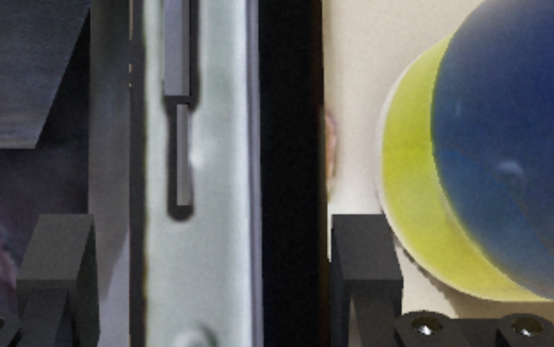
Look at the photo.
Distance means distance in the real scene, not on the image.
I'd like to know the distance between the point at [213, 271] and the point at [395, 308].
About 2.2 cm apart.
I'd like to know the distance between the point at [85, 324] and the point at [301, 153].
About 3.5 cm apart.
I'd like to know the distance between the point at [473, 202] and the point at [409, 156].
About 3.5 cm apart.
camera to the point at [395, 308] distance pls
About 12.9 cm.
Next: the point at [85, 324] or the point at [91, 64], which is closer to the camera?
The nearer one is the point at [85, 324].
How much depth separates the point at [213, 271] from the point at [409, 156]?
Depth difference is 16.7 cm.
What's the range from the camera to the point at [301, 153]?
Looks like 12.2 cm.
